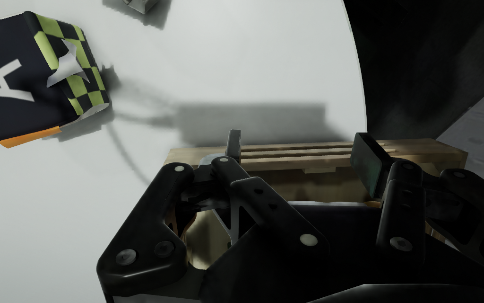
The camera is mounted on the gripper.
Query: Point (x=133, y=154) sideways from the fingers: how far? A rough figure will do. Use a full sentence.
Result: Lining my fingers up with point (x=133, y=154) takes a sideways move of 15 cm left.
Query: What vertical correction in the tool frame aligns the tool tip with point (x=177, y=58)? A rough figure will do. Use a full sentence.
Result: From the hand camera's perspective, point (x=177, y=58) is offset from the gripper centerline by 3 cm up.
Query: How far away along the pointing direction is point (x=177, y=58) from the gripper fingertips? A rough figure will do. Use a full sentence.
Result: Along the tool axis, point (x=177, y=58) sits beyond the tool tip by 13 cm.
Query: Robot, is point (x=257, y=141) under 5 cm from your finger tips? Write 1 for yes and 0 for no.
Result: 0
